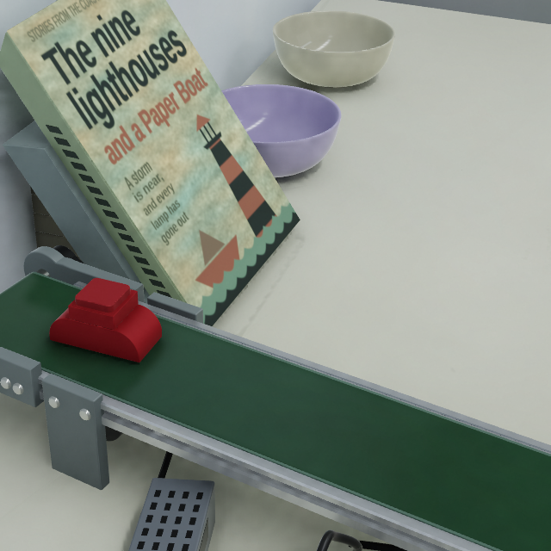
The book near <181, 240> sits 32.0 inches from the camera.
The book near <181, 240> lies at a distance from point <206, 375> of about 6.7 inches.
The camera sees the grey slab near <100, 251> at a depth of 31.5 inches.
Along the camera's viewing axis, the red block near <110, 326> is 26.3 inches out.
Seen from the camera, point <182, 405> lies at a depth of 25.3 inches.
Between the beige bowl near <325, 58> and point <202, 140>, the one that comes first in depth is point <202, 140>.
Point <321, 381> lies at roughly 26.2 inches from the camera.
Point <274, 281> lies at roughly 34.5 inches from the camera.
